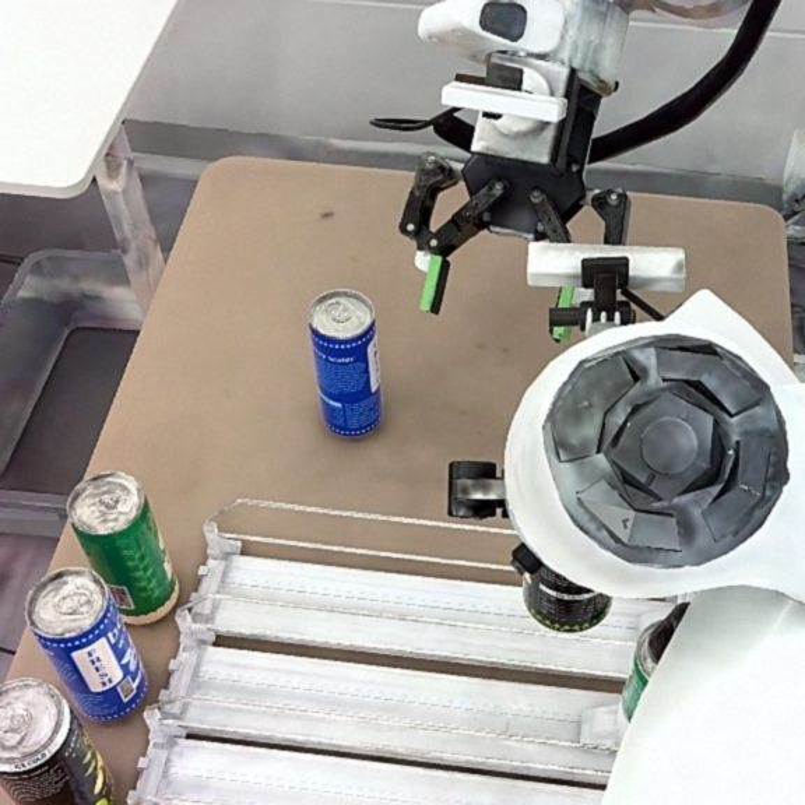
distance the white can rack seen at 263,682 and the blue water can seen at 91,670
127 millimeters
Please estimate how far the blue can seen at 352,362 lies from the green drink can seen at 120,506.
214 millimeters
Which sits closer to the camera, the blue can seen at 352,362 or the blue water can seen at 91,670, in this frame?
the blue water can
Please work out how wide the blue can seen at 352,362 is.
51 millimeters
